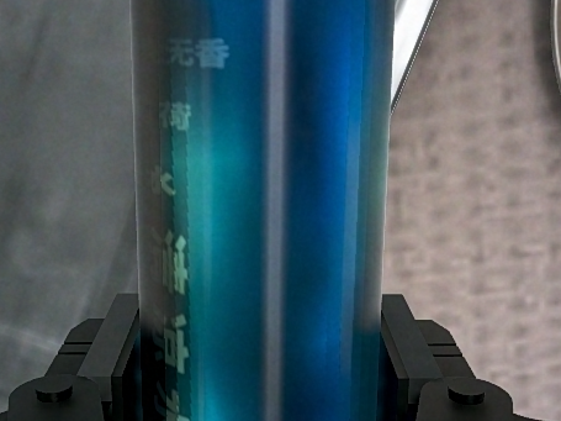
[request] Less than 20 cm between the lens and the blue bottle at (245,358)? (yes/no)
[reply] Yes.
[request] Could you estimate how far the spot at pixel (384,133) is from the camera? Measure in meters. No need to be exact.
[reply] Close to 0.12 m.
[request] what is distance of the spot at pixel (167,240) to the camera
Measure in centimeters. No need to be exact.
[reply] Somewhere near 12 cm.
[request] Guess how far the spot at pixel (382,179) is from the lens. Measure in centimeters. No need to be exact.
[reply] About 12 cm.
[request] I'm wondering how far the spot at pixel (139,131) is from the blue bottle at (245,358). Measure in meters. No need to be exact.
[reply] 0.04 m
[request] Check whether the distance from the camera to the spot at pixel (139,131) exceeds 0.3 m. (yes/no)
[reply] No.
